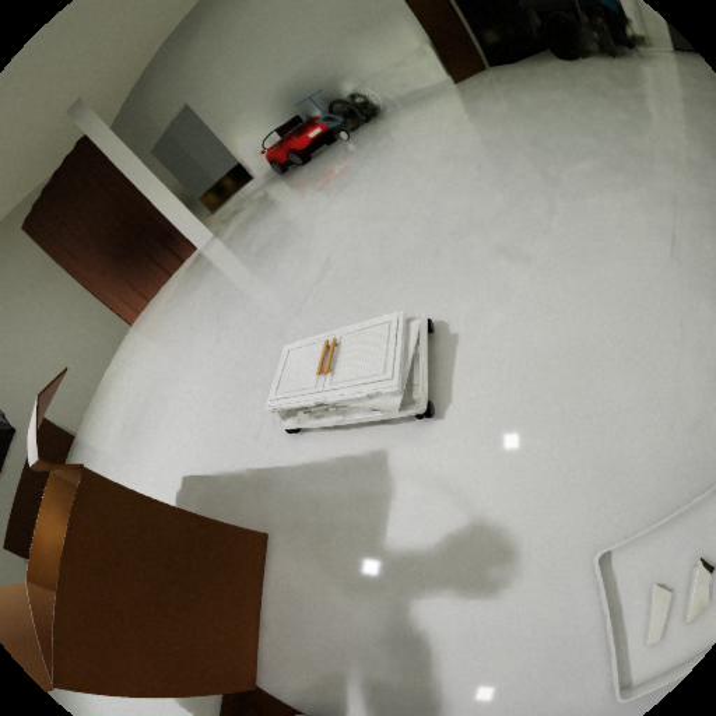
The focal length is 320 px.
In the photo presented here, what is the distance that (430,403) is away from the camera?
60.9cm

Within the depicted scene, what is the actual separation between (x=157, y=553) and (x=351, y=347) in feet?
1.93

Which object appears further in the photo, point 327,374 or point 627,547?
point 327,374

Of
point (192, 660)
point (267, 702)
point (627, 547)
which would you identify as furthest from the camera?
point (267, 702)

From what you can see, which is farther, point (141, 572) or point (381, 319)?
point (381, 319)

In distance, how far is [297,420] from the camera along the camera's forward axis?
74.5 cm

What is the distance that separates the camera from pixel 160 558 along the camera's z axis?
16.23 inches

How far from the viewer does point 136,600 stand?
0.33 metres

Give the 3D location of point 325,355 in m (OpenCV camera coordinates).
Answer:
(-0.075, -0.005, 0.721)

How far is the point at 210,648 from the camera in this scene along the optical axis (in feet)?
1.28

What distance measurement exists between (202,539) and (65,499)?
0.71 meters

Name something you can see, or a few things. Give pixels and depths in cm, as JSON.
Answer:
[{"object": "stacked panel", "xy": [393, 403], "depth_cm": 57.7}, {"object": "large open carton", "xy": [136, 582], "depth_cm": 35.0}, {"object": "white tray", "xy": [649, 550], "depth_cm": 25.9}, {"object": "white door panel", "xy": [311, 378], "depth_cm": 71.8}]

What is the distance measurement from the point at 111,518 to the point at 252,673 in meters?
0.47

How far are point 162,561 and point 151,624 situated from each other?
13.2 centimetres

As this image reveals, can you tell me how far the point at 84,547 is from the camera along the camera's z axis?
30.2cm

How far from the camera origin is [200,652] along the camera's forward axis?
14.49 inches

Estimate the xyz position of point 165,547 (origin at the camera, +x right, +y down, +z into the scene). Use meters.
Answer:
(-0.355, 0.350, 0.433)

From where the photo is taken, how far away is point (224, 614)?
460mm
